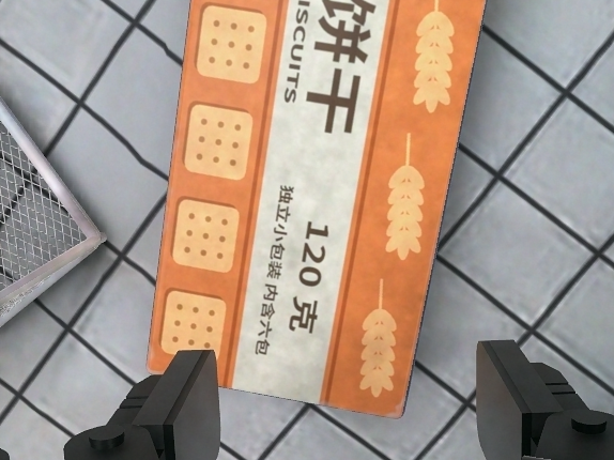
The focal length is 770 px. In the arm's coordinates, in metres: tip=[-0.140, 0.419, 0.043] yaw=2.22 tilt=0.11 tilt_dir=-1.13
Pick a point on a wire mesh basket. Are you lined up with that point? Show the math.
Wire mesh basket: pixel (70, 258)
Going straight down, the gripper lands at: (376, 284)
Gap right in the picture ≈ -0.113 m
Gap up in the picture ≈ 0.004 m
Picture right, in the arm's axes = (cos(yaw), sin(yaw)) = (cos(2.22), sin(2.22)) = (-0.605, 0.797)
Picture up, in the arm's axes = (-sin(yaw), cos(yaw)) = (-0.797, -0.605)
Move = gap right · picture right + gap up · picture up = -0.113 · (-0.605, 0.797) + 0.004 · (-0.797, -0.605) = (0.065, -0.092) m
New position = tip + move = (-0.140, 0.419) + (0.065, -0.092) = (-0.075, 0.327) m
Distance to move = √(0.065² + (-0.092)²) = 0.113 m
Lined up (within 0.02 m)? 0.113 ≥ 0.02, so no
